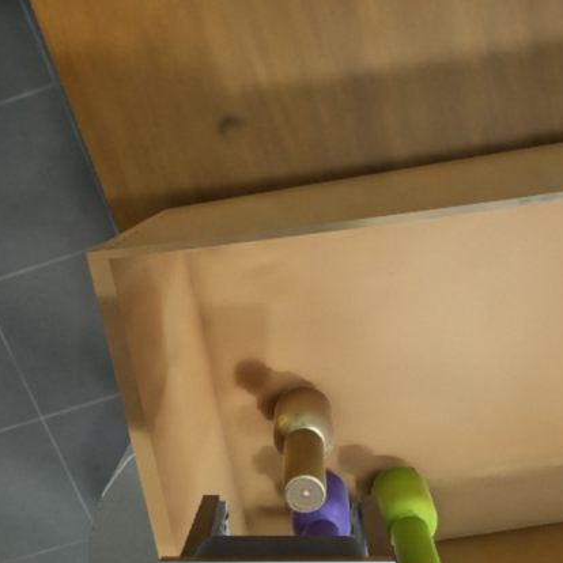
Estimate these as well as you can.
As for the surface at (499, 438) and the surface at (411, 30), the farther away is the surface at (499, 438).
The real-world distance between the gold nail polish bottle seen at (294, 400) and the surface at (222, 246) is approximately 0.087 meters.
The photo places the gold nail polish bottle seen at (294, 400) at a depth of 0.295 meters.
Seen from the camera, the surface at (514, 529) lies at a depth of 0.330 meters.
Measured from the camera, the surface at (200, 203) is 0.292 meters away.
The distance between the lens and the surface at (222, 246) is 0.293 meters.
